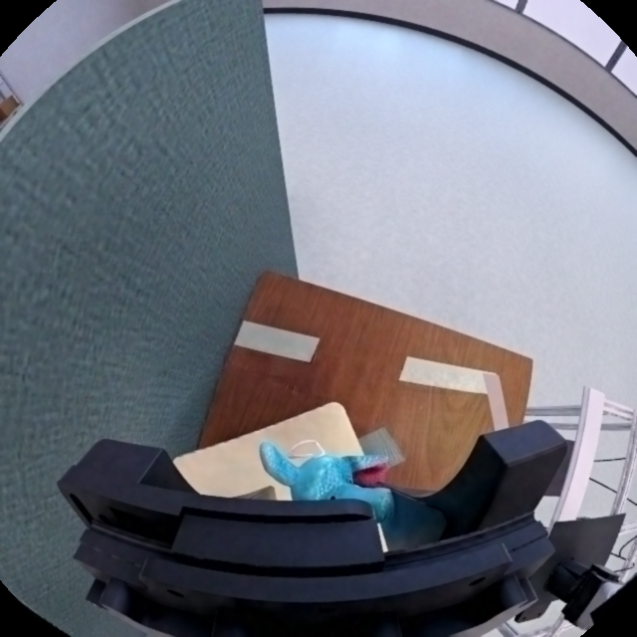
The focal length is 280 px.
As for pixel (362, 352) and the blue plush toy located at (320, 476), the farther away is pixel (362, 352).
Of pixel (357, 338) and pixel (218, 500), the lower depth value goes to pixel (218, 500).
In camera coordinates, pixel (341, 306) has a depth of 33.5 centimetres.
Relative to the camera, pixel (362, 427) sits at a depth of 29.7 centimetres.
The depth of pixel (623, 413) is 27.8 centimetres.
Pixel (587, 443) appears at a camera distance of 25.0 centimetres.
The estimated distance from pixel (623, 413) to the blue plush toy located at (320, 476) is 58.3 centimetres.
The straight-line distance between pixel (362, 427) and pixel (362, 352) is 8.5 centimetres.
